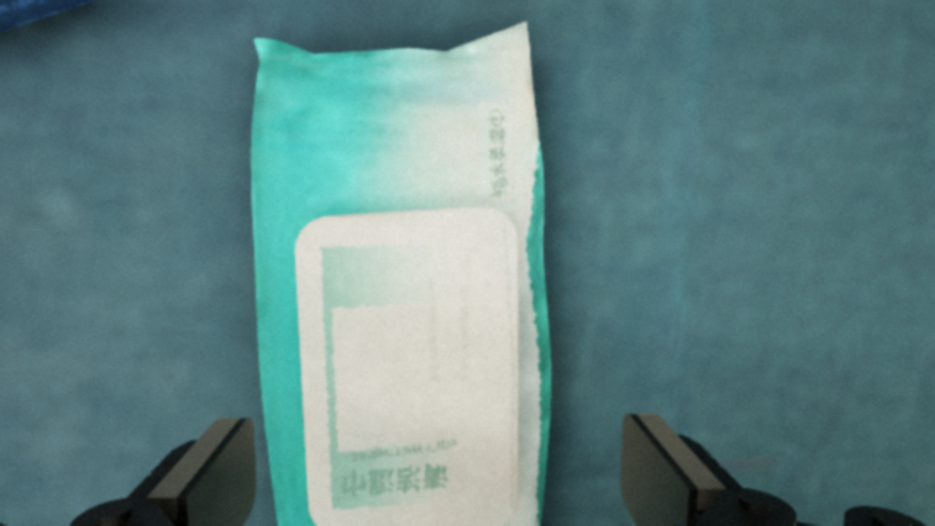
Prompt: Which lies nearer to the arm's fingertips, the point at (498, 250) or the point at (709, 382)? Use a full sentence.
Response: Weighing the point at (498, 250) against the point at (709, 382), the one closer to the hand is the point at (498, 250).

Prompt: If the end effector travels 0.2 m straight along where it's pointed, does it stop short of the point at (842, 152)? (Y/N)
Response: N

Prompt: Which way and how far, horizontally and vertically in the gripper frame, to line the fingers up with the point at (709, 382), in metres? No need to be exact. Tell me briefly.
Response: Move 0.11 m right and 0.02 m down.

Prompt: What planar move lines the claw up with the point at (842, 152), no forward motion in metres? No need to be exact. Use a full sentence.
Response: Aligning the claw with the point at (842, 152) in the tool frame takes 0.16 m right and 0.07 m up.

